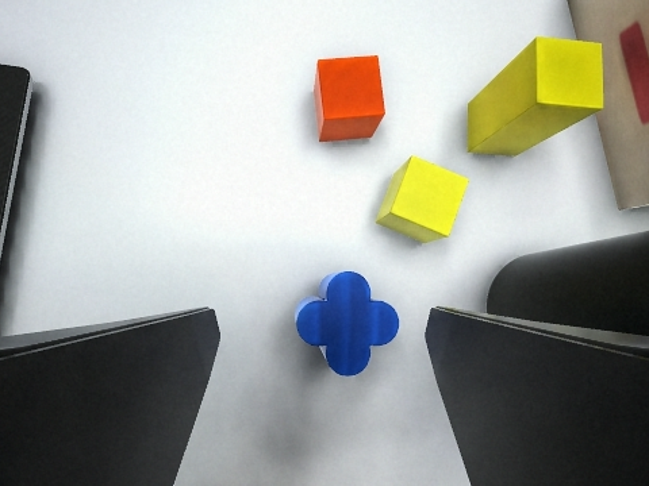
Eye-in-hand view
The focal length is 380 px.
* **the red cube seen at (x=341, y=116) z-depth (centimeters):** 18
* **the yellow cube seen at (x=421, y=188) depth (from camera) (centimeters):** 18
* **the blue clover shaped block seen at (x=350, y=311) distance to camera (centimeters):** 16
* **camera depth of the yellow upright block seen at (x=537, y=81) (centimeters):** 15
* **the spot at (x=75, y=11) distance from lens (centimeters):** 20
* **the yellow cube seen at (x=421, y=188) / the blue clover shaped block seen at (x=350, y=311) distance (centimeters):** 7
